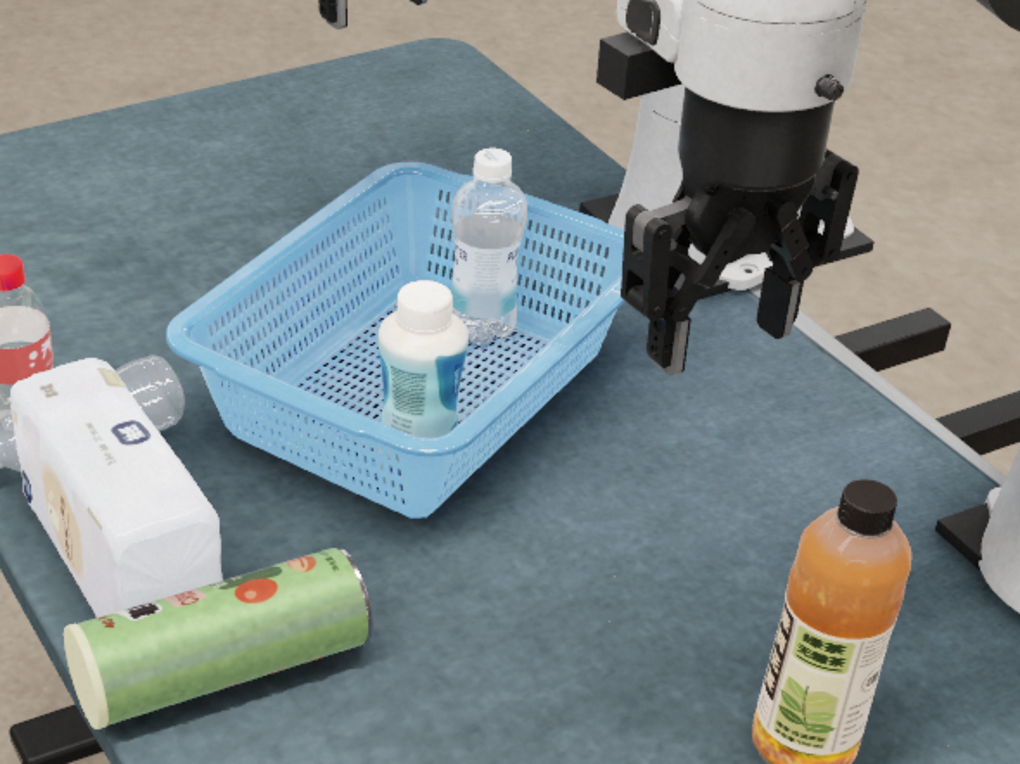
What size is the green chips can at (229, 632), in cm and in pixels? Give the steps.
Real span: about 18.7 cm
Edge pixels: (99, 672), (366, 592)
Apparent span = sqrt((366 - 99)^2 + (672 - 592)^2) = 279 px
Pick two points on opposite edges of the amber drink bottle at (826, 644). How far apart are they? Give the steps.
Real span: about 6.4 cm
Edge pixels: (776, 632), (883, 658)
Apparent span = sqrt((883 - 776)^2 + (658 - 632)^2) = 110 px
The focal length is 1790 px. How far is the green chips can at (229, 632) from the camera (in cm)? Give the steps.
Distance = focal length * real span / apparent span = 1790 * 18.7 / 279 = 120.0 cm
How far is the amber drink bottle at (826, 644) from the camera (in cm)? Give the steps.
Distance = focal length * real span / apparent span = 1790 * 6.4 / 110 = 104.1 cm
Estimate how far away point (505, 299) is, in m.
1.49
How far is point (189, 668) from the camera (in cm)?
116.3
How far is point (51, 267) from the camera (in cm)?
162.4
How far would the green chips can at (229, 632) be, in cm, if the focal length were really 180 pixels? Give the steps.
Distance = focal length * real span / apparent span = 180 * 18.7 / 279 = 12.1 cm
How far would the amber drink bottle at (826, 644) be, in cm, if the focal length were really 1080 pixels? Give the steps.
Distance = focal length * real span / apparent span = 1080 * 6.4 / 110 = 62.8 cm
